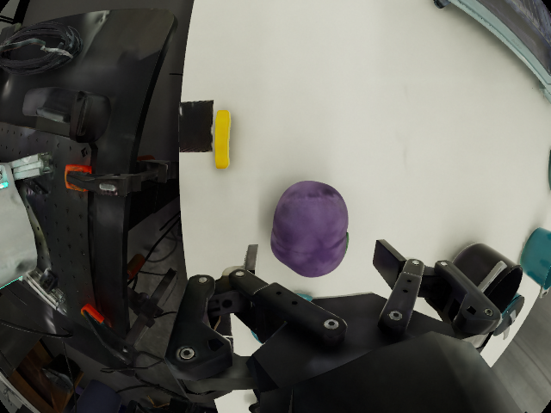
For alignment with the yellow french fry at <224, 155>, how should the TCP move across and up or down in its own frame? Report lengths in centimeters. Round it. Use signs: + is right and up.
-8, 7
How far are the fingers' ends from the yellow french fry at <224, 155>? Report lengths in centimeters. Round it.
11
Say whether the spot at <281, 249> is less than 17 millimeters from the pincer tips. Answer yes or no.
no
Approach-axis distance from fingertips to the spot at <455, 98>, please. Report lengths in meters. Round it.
0.06
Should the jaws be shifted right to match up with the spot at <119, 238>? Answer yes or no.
no
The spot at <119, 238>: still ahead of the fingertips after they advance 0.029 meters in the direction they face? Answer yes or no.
yes
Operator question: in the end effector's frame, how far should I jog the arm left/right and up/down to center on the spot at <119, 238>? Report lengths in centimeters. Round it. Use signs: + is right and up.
-21, -2
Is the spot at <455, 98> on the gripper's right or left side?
right
